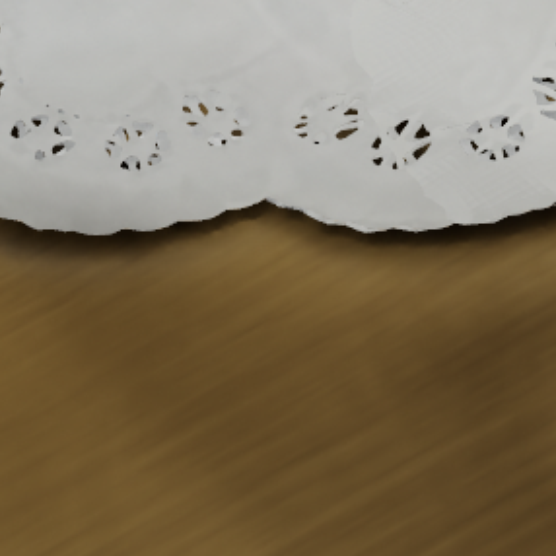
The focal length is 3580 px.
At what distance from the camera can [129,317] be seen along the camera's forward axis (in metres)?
0.610

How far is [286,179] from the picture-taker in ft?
2.042

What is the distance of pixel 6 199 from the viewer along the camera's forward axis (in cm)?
61.8

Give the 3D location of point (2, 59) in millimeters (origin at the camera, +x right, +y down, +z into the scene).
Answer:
(-49, -39, 642)

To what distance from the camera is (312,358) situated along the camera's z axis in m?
0.604

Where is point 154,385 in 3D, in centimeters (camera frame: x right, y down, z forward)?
(-2.1, 1.8, 60.1)

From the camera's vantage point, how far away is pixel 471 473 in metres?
0.589

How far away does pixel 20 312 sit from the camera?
0.611 metres

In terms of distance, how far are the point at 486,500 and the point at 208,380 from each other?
0.171 feet

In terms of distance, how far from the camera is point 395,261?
617mm

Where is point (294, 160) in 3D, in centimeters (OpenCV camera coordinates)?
(0.3, -2.1, 62.6)

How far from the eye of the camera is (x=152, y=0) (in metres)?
0.652

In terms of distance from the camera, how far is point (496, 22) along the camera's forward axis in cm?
64.5
